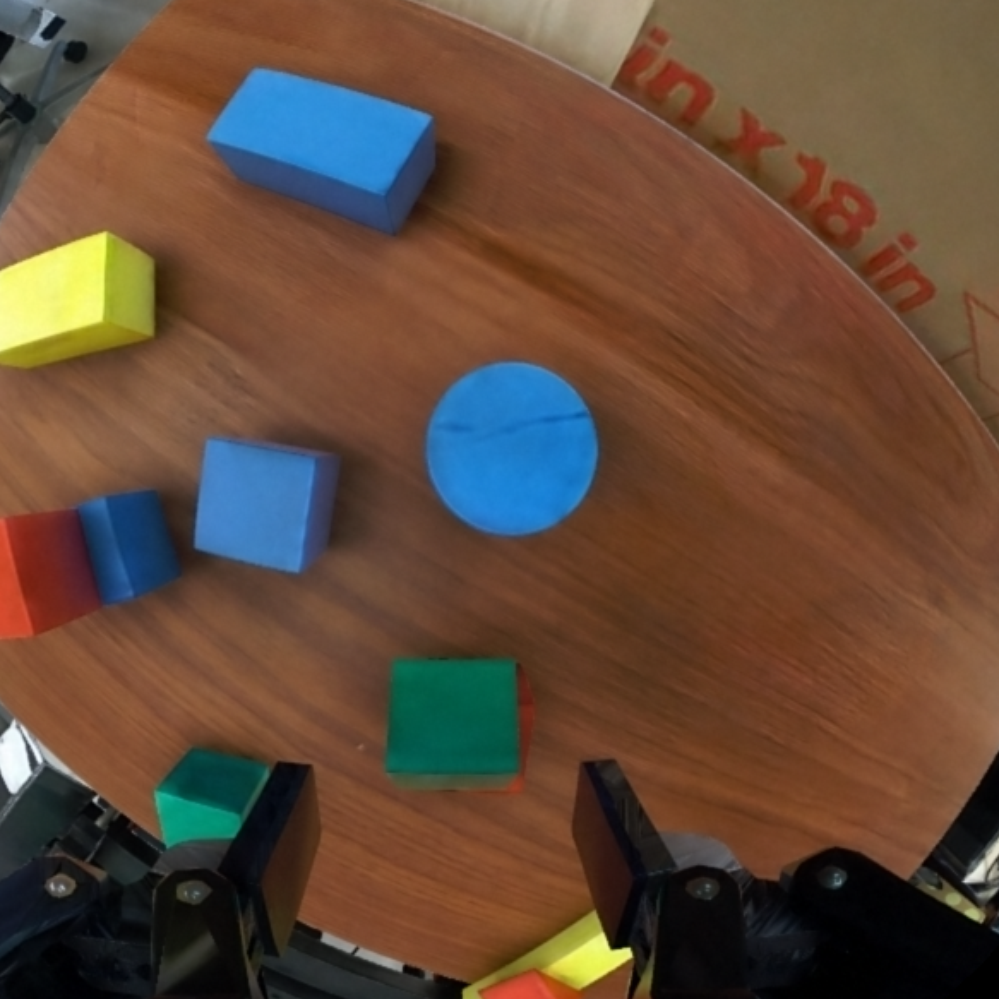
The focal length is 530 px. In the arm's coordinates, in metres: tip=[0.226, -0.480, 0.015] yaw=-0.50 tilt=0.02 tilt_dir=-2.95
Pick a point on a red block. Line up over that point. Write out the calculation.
Red block: at (540, 996)
Going straight down, the gripper lands at: (447, 776)
Gap right in the image ≈ 0.038 m
Gap up in the image ≈ -0.145 m
Image right, in the arm's axes = (cos(yaw), sin(yaw)) = (cos(-0.50), sin(-0.50)) = (0.878, -0.479)
Image up, in the arm's axes = (-sin(yaw), cos(yaw)) = (0.479, 0.878)
Move = gap right × image right + gap up × image up = 0.038 × (0.878, -0.479) + (-0.145) × (0.479, 0.878) = (-0.036, -0.146) m
Goal = tip + move = (0.226, -0.480) + (-0.036, -0.146) = (0.190, -0.626) m
Distance to move = √((-0.036)² + (-0.146)²) = 0.150 m
Lined up before moving (within 0.02 m)? 0.150 ≥ 0.02, so no
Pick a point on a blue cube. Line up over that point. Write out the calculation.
Blue cube: at (245, 509)
Going straight down, the gripper lands at: (447, 776)
Gap right in the image ≈ -0.049 m
Gap up in the image ≈ 0.058 m
Image right, in the arm's axes = (cos(yaw), sin(yaw)) = (cos(-0.50), sin(-0.50)) = (0.878, -0.479)
Image up, in the arm's axes = (-sin(yaw), cos(yaw)) = (0.479, 0.878)
Move = gap right × image right + gap up × image up = -0.049 × (0.878, -0.479) + 0.058 × (0.479, 0.878) = (-0.015, 0.074) m
Goal = tip + move = (0.226, -0.480) + (-0.015, 0.074) = (0.211, -0.406) m
Distance to move = √((-0.015)² + 0.074²) = 0.076 m
Lined up before moving (within 0.02 m)? 0.076 ≥ 0.02, so no
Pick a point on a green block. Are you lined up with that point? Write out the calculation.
Green block: at (449, 711)
Going straight down, the gripper lands at: (447, 776)
Gap right in the image ≈ 0.001 m
Gap up in the image ≈ 0.013 m
Image right, in the arm's axes = (cos(yaw), sin(yaw)) = (cos(-0.50), sin(-0.50)) = (0.878, -0.479)
Image up, in the arm's axes = (-sin(yaw), cos(yaw)) = (0.479, 0.878)
Move = gap right × image right + gap up × image up = 0.001 × (0.878, -0.479) + 0.013 × (0.479, 0.878) = (0.007, 0.011) m
Goal = tip + move = (0.226, -0.480) + (0.007, 0.011) = (0.233, -0.469) m
Distance to move = √(0.007² + 0.011²) = 0.013 m
Lined up (within 0.02 m)? 0.013 < 0.02, so yes
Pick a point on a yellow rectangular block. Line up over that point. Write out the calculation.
Yellow rectangular block: at (96, 300)
Going straight down, the gripper lands at: (447, 776)
Gap right in the image ≈ -0.097 m
Gap up in the image ≈ 0.113 m
Image right, in the arm's axes = (cos(yaw), sin(yaw)) = (cos(-0.50), sin(-0.50)) = (0.878, -0.479)
Image up, in the arm's axes = (-sin(yaw), cos(yaw)) = (0.479, 0.878)
Move = gap right × image right + gap up × image up = -0.097 × (0.878, -0.479) + 0.113 × (0.479, 0.878) = (-0.031, 0.146) m
Goal = tip + move = (0.226, -0.480) + (-0.031, 0.146) = (0.195, -0.334) m
Distance to move = √((-0.031)² + 0.146²) = 0.149 m
Lined up before moving (within 0.02 m)? 0.149 ≥ 0.02, so no
